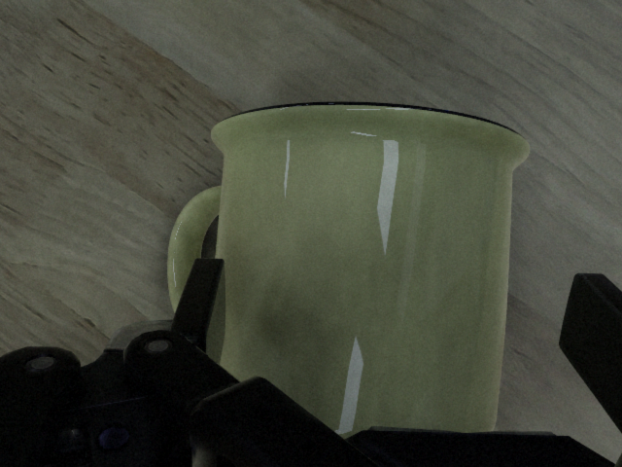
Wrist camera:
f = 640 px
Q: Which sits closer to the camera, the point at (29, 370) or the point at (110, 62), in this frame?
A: Pretty sure it's the point at (29, 370).
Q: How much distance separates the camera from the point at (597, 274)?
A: It's roughly 0.155 meters from the lens.
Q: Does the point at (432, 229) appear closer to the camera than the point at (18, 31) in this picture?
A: yes
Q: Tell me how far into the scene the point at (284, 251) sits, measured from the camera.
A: Close to 0.158 meters.
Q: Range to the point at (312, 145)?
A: The depth is 0.158 meters.
